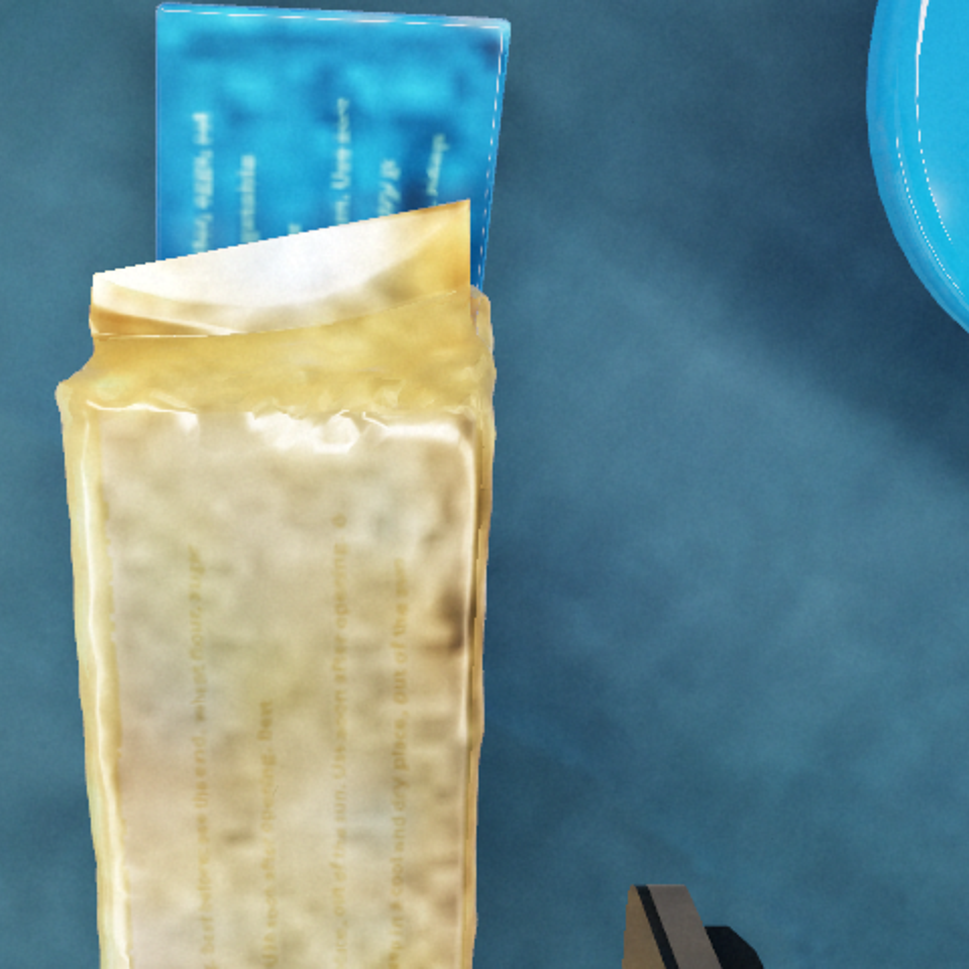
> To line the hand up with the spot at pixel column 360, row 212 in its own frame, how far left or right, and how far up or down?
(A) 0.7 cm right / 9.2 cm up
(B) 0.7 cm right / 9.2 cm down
(A) 0.7 cm right / 9.2 cm up
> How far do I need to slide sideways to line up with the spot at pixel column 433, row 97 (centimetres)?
1.8 cm right
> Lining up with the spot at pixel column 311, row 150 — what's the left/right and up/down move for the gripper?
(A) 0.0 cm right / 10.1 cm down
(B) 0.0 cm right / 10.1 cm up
(B) 0.0 cm right / 10.1 cm up
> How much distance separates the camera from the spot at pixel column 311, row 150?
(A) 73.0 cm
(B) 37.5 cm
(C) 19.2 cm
(C) 19.2 cm
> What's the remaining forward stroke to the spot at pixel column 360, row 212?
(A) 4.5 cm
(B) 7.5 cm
(A) 4.5 cm
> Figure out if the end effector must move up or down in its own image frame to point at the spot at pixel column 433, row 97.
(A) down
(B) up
(B) up
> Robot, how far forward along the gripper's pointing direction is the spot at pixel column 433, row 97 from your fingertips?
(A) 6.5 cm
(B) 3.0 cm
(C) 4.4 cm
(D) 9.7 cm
(C) 4.4 cm
